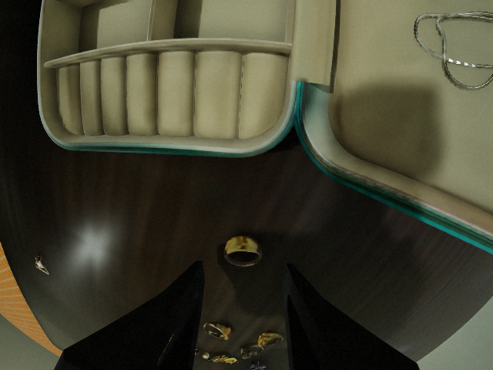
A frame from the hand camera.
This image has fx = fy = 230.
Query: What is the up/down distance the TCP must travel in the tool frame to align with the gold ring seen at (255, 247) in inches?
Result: up by 0.3 inches
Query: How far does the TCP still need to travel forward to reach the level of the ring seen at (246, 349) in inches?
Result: 0.4 inches
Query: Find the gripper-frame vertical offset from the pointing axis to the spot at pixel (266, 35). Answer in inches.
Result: up by 4.0 inches
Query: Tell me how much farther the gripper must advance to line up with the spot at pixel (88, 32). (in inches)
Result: 0.4 inches
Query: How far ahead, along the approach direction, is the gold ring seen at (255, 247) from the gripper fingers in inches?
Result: 0.4 inches
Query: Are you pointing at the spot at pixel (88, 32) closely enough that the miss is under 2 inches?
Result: no
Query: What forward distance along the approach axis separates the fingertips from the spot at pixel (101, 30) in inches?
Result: 0.4 inches
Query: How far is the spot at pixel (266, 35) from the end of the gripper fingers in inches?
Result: 4.0 inches
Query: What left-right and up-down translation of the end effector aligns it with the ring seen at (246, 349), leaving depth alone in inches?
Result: right by 0.0 inches; down by 4.5 inches
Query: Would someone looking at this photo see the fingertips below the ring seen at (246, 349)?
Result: no
